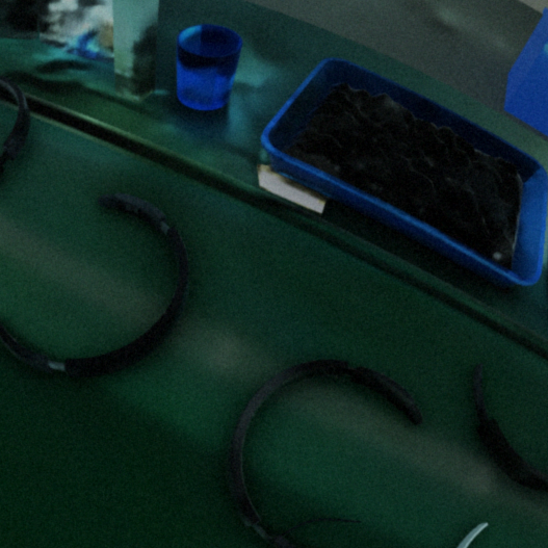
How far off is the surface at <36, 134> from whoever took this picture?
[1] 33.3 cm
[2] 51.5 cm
2
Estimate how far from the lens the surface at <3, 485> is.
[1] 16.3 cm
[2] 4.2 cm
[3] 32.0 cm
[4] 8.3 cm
3
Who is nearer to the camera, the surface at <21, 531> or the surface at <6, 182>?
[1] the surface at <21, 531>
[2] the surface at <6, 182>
1
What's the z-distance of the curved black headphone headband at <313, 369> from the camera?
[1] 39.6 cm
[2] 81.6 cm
1
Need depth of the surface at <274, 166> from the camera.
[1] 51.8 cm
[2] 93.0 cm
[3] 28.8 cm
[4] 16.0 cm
1
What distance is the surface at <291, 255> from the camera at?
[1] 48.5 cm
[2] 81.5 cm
1
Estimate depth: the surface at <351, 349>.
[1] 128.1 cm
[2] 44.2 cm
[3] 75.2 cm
2
